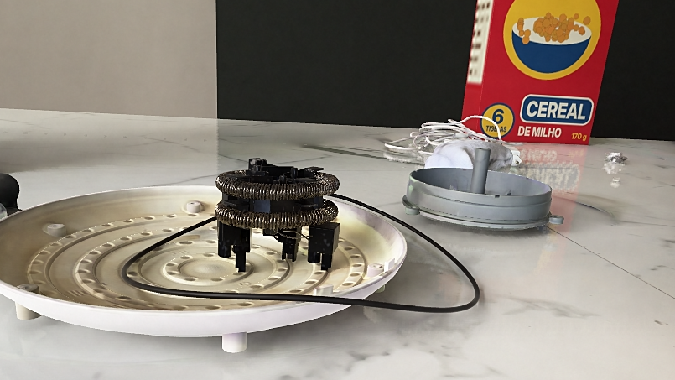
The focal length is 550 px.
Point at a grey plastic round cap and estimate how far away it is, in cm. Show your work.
Pixel: (464, 207)
Edges: (407, 183), (551, 193)
Size in the image = √((551 - 407)² + (193 - 183)²) = 144 px
Real size ≈ 10.2 cm
Distance = focal length × real size / size in the image = 550 × 10.2 / 144 = 39.0 cm
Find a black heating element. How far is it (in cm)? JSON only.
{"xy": [257, 190], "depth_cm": 23.6}
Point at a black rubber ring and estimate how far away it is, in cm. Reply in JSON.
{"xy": [368, 304], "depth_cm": 20.0}
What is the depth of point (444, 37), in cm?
185.5
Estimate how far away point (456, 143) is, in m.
0.57
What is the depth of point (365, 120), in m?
1.91
